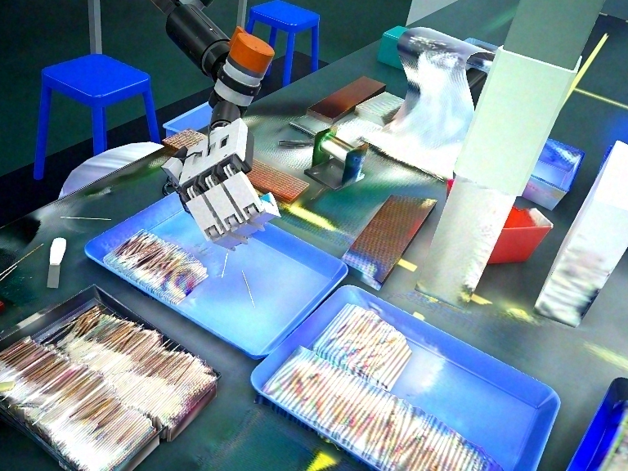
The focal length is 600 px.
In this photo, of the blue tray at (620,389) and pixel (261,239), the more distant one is pixel (261,239).
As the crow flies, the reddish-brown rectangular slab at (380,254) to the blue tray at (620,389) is 17 in.
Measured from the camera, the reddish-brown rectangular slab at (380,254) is 42 in away.
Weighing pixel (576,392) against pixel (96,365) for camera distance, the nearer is pixel (96,365).
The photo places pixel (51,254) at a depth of 37 in.
